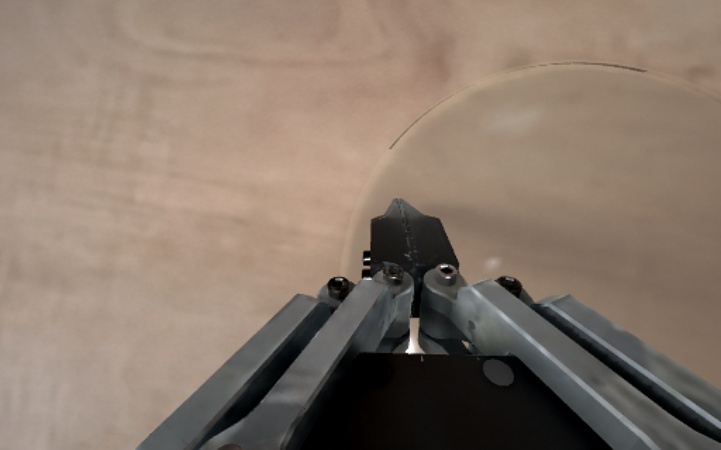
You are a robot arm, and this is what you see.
lens-to-point at (430, 333) distance: 2.8 inches.
lens-to-point at (399, 304) distance: 2.5 inches.
lens-to-point at (403, 308) distance: 2.6 inches.
lens-to-point at (645, 380) distance: 1.5 inches.
